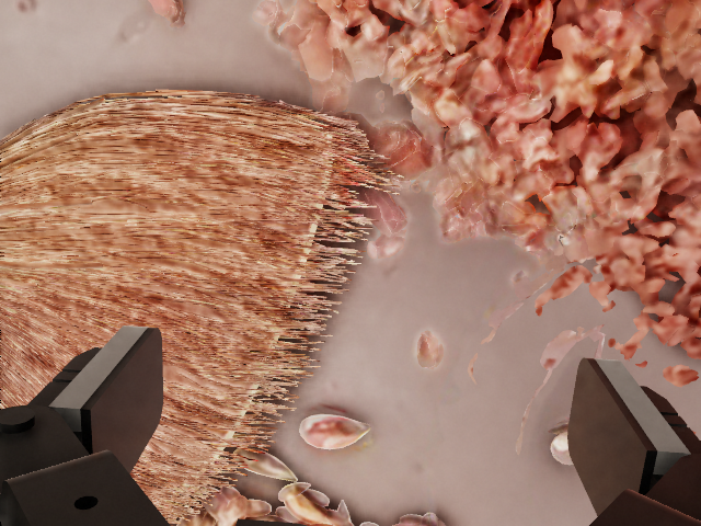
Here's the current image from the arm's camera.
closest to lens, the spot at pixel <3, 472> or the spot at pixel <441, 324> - The spot at pixel <3, 472>
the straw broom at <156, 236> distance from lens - 359 millimeters
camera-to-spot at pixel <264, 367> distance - 381 millimeters
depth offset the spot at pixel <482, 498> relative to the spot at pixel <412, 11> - 56 millimeters
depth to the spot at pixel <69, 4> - 377 millimeters
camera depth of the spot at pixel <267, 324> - 370 millimeters
